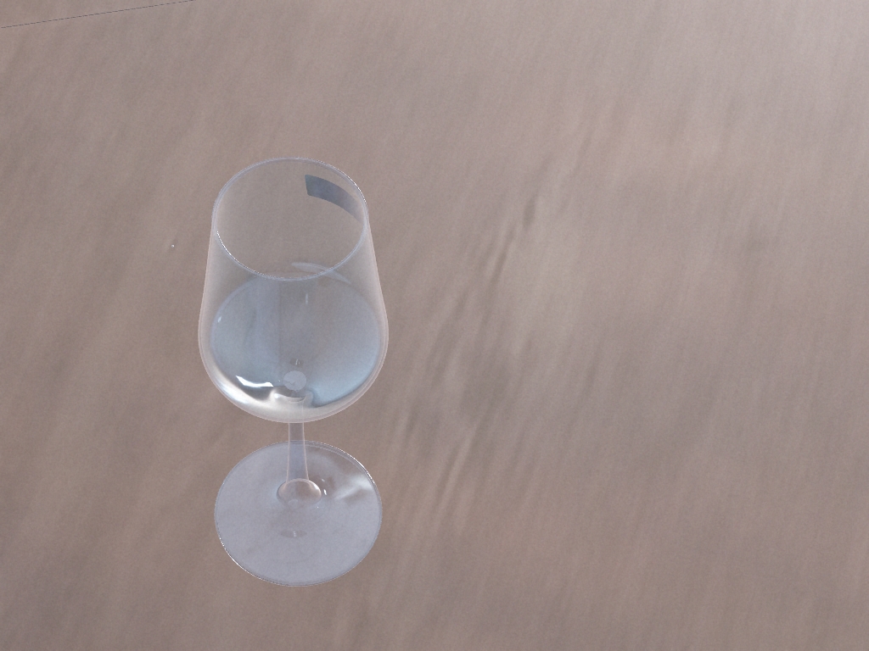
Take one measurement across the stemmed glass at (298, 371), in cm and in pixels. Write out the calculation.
Real size ≈ 6.8 cm
Opposite edges: (206, 371), (379, 371)
Apparent size = 379 - 206 = 173 px
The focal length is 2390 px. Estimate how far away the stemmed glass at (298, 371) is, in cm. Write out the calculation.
Distance = focal length * real size / apparent size = 2390 * 6.8 / 173 = 93.9 cm
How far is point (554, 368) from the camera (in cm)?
113.2
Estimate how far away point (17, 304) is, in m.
1.142
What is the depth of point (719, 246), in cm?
117.6
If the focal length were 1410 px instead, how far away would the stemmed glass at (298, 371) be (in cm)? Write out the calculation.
Distance = focal length * real size / apparent size = 1410 * 6.8 / 173 = 55.4 cm
